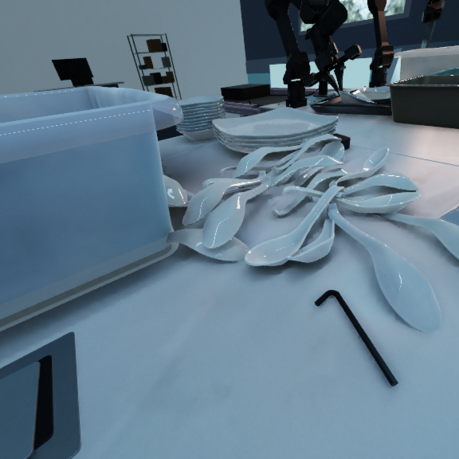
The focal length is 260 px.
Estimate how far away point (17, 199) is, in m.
0.173
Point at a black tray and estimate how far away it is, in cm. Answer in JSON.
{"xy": [331, 104], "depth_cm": 80.3}
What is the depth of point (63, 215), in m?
0.196
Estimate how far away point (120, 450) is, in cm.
13.7
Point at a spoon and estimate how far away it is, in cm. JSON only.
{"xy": [324, 238], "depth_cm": 27.6}
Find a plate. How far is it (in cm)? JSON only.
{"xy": [277, 119], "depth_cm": 67.0}
